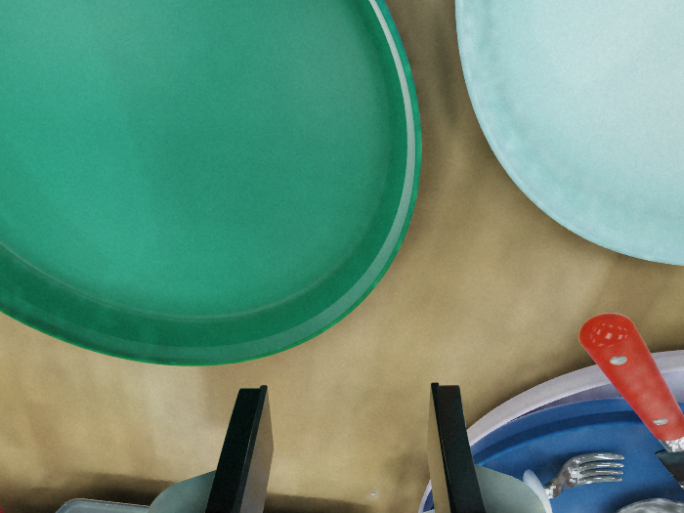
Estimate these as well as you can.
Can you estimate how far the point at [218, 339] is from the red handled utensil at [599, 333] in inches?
about 6 inches
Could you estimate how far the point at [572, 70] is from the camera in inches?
about 6 inches
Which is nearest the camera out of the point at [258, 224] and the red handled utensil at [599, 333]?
the red handled utensil at [599, 333]
